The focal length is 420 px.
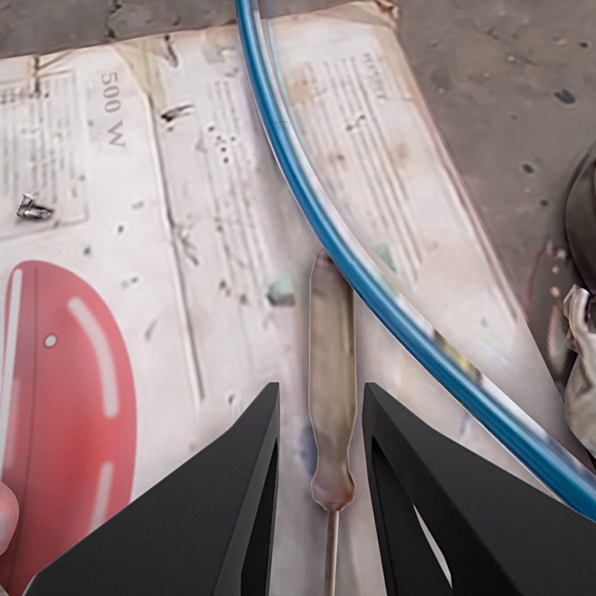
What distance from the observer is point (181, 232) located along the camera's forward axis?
0.522 ft

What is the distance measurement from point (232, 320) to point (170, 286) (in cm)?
2.6

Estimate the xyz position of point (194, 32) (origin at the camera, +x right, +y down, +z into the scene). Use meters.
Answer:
(-0.048, -0.122, 0.193)

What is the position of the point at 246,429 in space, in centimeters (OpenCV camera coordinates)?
(-1.0, 2.5, 8.0)

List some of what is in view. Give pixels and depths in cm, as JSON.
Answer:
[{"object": "blue hose", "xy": [548, 458], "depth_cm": 10.2}, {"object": "screwdriver", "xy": [332, 372], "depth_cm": 12.7}]

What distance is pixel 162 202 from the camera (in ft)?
0.536

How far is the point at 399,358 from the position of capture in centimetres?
14.3

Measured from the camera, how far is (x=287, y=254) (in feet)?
0.511

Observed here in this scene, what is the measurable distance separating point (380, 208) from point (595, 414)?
0.096 metres

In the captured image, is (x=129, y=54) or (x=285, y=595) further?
(x=129, y=54)

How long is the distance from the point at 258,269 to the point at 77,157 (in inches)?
3.54

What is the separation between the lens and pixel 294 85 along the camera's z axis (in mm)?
182

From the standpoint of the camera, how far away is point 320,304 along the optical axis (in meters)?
0.136

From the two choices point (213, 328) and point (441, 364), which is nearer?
point (441, 364)

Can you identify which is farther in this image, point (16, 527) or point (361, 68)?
point (361, 68)

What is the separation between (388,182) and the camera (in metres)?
0.166

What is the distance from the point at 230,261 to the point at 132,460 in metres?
0.074

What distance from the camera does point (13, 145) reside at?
0.566ft
